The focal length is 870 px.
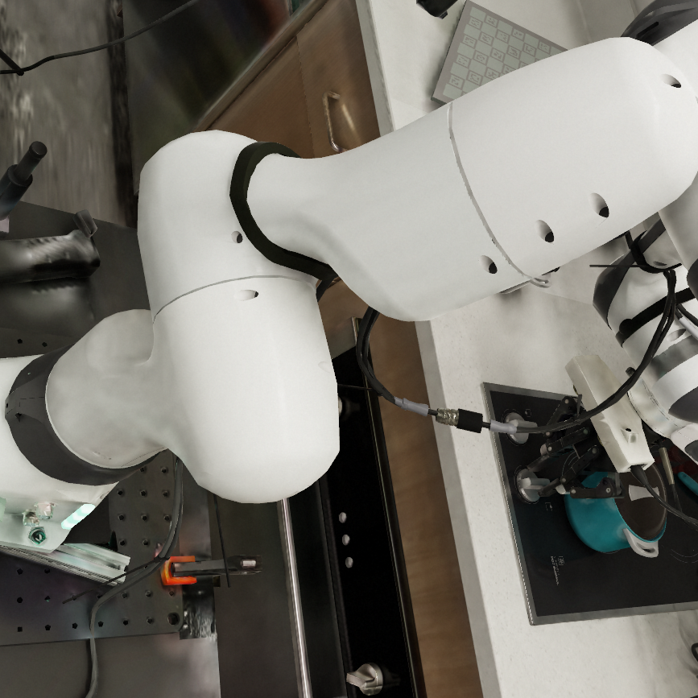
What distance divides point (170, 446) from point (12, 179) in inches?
16.81

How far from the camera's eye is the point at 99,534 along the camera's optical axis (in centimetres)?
81.7

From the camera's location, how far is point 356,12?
1.343 metres

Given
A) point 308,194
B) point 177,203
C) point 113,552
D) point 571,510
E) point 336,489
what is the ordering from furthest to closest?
point 336,489, point 571,510, point 113,552, point 177,203, point 308,194

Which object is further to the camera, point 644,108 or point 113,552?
point 113,552

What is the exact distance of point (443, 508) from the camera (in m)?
1.079

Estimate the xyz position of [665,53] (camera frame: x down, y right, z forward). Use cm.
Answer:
(-16.1, 17.2, 47.9)

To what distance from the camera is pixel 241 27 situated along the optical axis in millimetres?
1575

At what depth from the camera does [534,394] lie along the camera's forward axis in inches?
46.57

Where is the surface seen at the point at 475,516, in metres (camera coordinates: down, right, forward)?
(0.196, 0.148, 1.027)

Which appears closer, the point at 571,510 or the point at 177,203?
the point at 177,203

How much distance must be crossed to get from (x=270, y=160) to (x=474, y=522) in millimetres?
606

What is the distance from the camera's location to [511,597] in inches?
39.96

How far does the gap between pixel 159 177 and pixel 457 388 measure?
607mm

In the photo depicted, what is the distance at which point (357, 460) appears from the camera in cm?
117.7

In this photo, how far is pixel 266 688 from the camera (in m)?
1.267

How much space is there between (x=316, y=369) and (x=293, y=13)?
1.070m
